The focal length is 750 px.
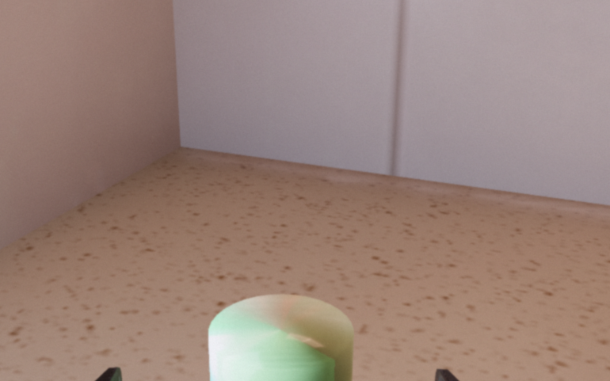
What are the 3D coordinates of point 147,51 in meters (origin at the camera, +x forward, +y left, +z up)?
(0.902, 0.191, 0.168)

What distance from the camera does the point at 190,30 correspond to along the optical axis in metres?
0.945

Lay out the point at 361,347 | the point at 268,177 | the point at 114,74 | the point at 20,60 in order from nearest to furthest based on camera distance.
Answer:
the point at 361,347 < the point at 20,60 < the point at 114,74 < the point at 268,177

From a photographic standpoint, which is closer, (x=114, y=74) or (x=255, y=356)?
(x=255, y=356)

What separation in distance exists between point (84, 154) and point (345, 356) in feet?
2.315

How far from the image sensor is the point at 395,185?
34.69 inches

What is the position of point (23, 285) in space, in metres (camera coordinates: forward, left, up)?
(0.644, 0.245, -0.083)

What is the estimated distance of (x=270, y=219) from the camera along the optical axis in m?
0.786

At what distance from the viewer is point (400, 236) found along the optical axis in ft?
2.458

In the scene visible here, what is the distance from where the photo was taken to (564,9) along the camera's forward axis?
78.1 cm

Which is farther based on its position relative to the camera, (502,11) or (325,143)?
(325,143)

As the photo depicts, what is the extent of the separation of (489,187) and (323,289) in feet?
1.035

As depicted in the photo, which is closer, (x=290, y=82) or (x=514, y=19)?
(x=514, y=19)

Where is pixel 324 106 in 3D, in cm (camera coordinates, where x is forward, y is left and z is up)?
(91.4, -2.4, 10.3)

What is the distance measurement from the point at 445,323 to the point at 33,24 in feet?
1.545

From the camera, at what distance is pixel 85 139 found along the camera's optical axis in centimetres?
81.1

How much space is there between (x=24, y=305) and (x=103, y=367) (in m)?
0.122

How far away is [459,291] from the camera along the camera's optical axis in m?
0.647

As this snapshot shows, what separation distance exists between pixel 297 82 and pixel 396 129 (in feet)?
0.442

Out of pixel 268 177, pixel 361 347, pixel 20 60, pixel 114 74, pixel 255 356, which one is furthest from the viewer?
pixel 268 177

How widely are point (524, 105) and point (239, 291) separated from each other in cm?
39.6

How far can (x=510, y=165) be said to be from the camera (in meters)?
0.857

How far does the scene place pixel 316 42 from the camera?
890mm
